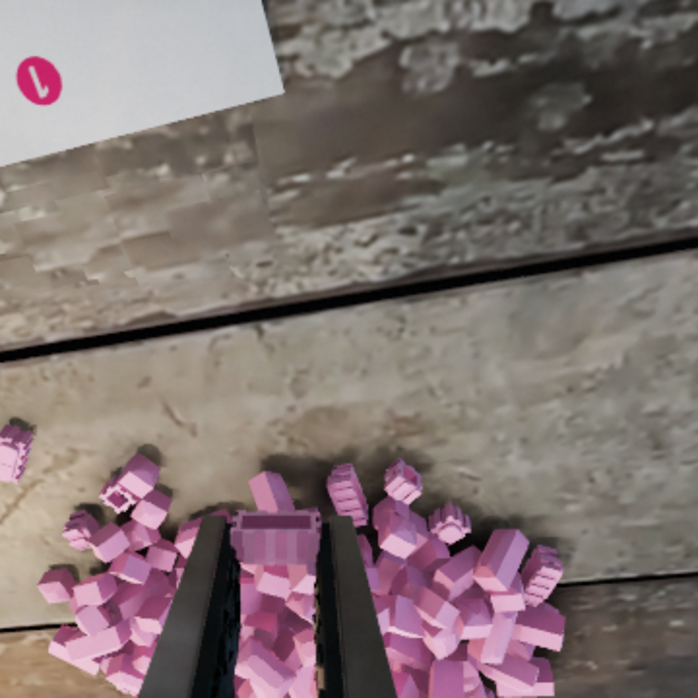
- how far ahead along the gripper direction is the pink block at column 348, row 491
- ~50mm
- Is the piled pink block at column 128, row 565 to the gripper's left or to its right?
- left
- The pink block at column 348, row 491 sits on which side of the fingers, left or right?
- right
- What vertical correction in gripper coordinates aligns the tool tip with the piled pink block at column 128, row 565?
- down by 33mm
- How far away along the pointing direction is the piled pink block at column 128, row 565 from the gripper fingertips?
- ~55mm
